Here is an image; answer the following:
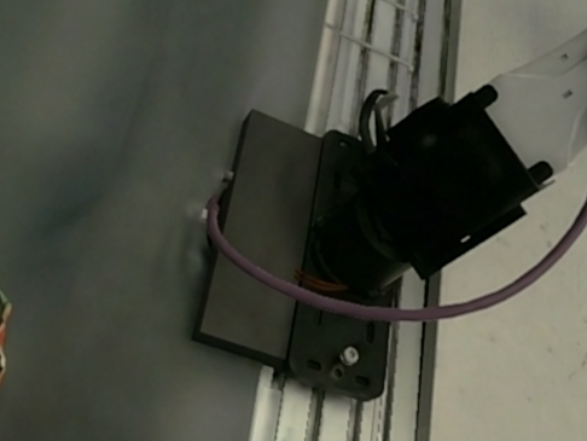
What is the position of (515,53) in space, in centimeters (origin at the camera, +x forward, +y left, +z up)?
(73.7, -22.2, 16.7)

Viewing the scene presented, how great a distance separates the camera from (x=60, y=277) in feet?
1.42

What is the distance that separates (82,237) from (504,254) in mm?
350

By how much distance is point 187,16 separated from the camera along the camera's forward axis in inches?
22.43

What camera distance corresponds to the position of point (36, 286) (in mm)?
424

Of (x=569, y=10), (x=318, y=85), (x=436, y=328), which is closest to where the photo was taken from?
(x=436, y=328)

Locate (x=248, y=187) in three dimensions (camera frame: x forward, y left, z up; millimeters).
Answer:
(500, 32, 23)

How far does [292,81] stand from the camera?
1.932ft

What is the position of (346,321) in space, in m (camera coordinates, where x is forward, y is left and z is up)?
(0.481, -0.035, -0.069)

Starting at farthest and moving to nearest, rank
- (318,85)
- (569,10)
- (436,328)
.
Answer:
(569,10) > (318,85) > (436,328)

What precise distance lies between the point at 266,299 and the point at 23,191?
0.559ft

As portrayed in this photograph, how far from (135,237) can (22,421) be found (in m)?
0.14

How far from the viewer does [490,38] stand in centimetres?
73.1

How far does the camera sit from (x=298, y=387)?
0.48 m

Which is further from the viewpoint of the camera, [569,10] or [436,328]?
[569,10]

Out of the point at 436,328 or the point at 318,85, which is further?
the point at 318,85

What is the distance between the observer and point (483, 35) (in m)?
0.73

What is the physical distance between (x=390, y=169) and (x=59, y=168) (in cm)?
21.4

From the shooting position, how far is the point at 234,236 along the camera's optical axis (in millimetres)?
479

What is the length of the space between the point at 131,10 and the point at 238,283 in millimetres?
236

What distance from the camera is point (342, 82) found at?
2.026 ft

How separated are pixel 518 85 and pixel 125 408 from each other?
0.29m
